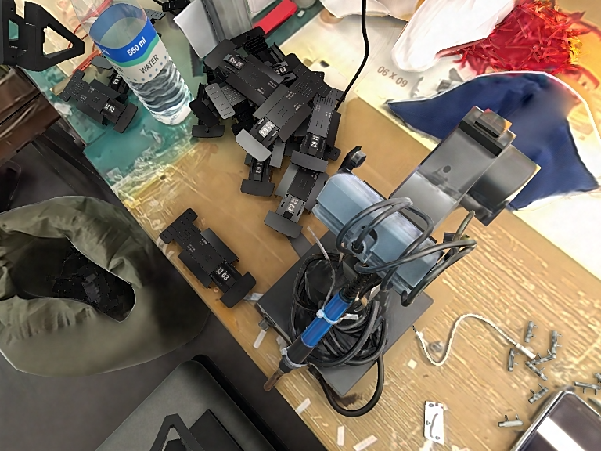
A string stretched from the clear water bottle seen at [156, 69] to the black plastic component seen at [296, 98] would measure 6.3 inches.
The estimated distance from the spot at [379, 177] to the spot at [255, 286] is 7.7 inches.
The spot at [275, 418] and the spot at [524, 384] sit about 33.0 inches from each other.
